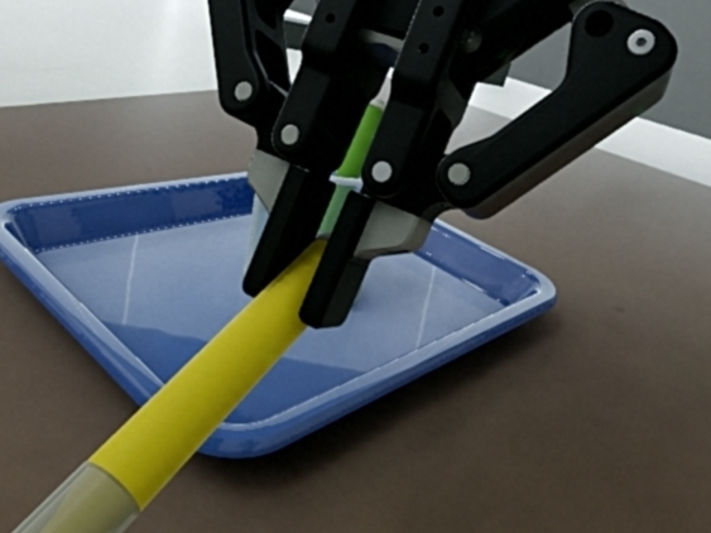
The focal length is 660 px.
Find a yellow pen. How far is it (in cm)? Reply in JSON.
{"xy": [172, 421], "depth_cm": 14.6}
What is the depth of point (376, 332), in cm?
42.3
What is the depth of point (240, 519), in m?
0.28
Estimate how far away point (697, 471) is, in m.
0.37
